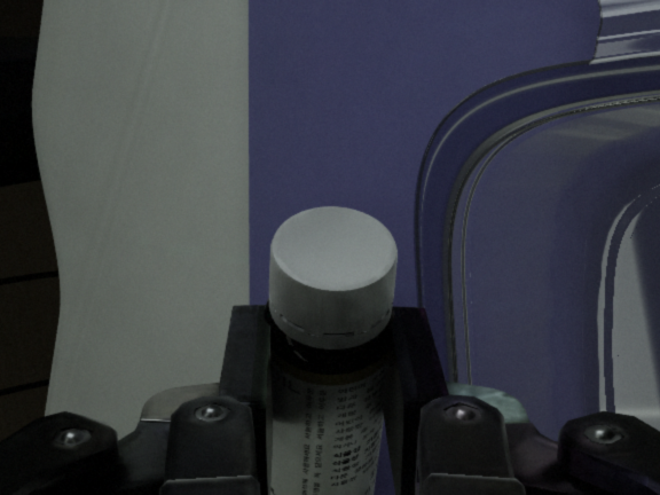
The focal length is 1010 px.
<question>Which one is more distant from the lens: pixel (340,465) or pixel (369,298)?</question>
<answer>pixel (340,465)</answer>
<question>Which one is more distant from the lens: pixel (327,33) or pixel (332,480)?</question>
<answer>pixel (327,33)</answer>
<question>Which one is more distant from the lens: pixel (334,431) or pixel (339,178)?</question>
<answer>pixel (339,178)</answer>
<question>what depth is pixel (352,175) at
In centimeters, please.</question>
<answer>approx. 31.4 centimeters</answer>
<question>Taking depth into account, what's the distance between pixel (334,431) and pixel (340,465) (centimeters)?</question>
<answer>approx. 1.1 centimeters</answer>
